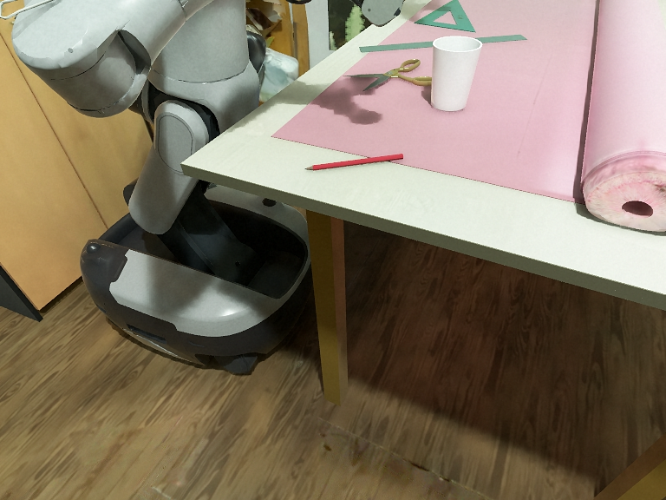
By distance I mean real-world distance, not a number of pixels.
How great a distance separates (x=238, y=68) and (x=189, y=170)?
0.365 meters

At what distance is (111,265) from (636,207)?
132.3cm

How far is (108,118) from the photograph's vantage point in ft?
5.458

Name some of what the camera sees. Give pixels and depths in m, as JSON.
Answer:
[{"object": "long green ruler", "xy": [364, 48], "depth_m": 1.064}, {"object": "white cup", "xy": [446, 92], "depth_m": 0.768}, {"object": "gold handled scissors", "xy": [423, 79], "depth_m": 0.898}, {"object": "red pencil", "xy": [362, 161], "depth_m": 0.672}, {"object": "green set square", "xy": [455, 11], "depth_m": 1.270}]

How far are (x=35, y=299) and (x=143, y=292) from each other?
0.620m

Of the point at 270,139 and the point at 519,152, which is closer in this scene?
the point at 519,152

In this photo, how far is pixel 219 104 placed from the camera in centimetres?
94.5

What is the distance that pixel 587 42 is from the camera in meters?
1.040

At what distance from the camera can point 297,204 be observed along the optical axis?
2.090 feet

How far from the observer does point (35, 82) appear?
139.8 cm

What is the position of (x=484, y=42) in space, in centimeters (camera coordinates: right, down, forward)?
(37.3, -51.0, 106.0)

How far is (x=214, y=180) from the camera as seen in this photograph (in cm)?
69.1

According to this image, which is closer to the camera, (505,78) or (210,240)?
(505,78)

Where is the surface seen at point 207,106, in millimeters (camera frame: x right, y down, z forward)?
(-277, -317, 949)

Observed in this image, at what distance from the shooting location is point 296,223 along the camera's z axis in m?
1.475

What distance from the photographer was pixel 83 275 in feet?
4.396

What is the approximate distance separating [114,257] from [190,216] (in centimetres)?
26.0

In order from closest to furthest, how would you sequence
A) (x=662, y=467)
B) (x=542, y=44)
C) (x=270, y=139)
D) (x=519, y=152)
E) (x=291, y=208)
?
1. (x=519, y=152)
2. (x=270, y=139)
3. (x=662, y=467)
4. (x=542, y=44)
5. (x=291, y=208)
